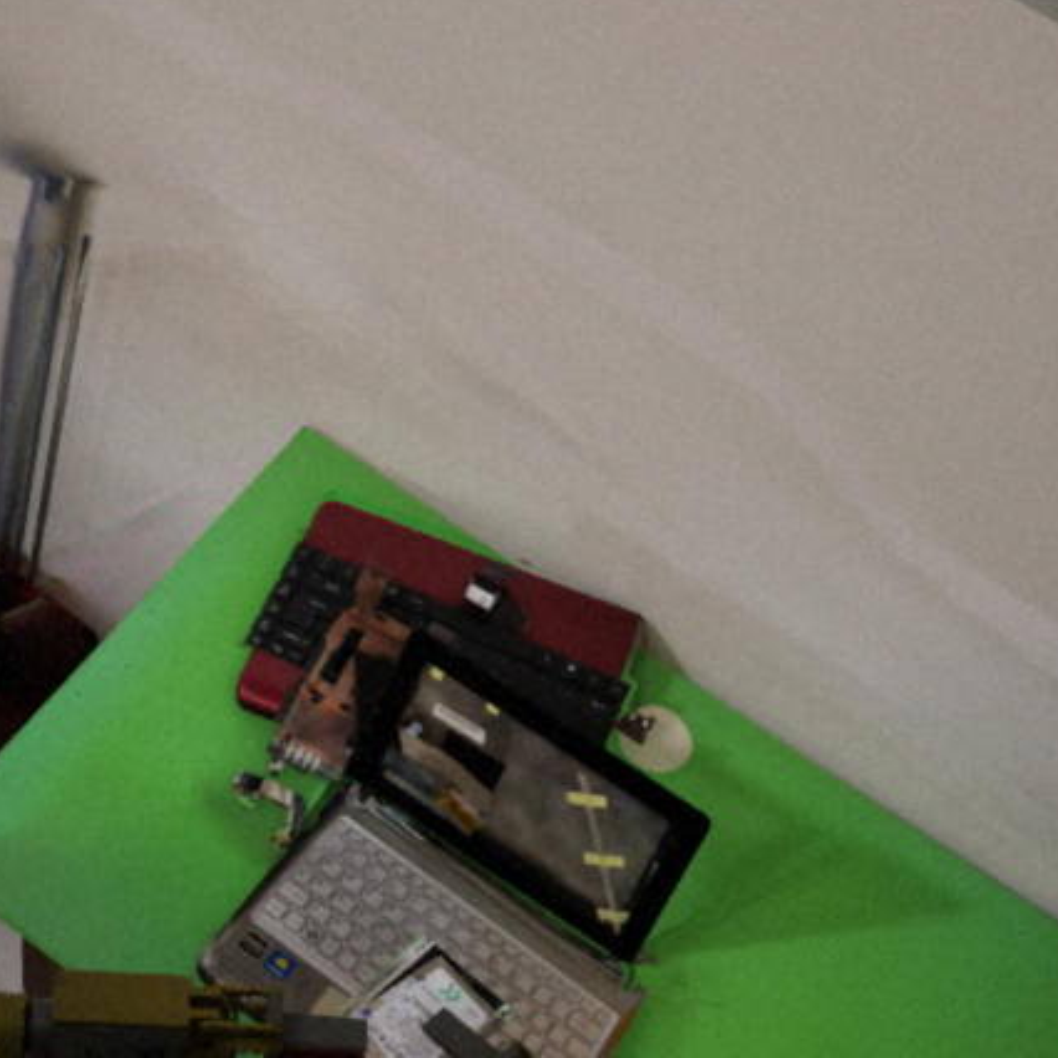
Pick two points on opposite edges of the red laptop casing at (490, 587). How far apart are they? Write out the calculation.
Actual span: about 28.8 cm
Endpoints: (315, 512), (631, 648)
Span in the image = sqrt((631 - 315)^2 + (648 - 512)^2) = 344 px
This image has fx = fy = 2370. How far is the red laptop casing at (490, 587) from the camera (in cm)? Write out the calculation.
Distance = focal length * actual span / span in the image = 2370 * 28.8 / 344 = 198.4 cm
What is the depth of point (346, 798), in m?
1.873
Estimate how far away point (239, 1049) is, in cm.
168.0
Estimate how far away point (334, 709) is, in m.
1.908
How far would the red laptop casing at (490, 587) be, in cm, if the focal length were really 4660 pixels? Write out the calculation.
Distance = focal length * actual span / span in the image = 4660 * 28.8 / 344 = 390.1 cm
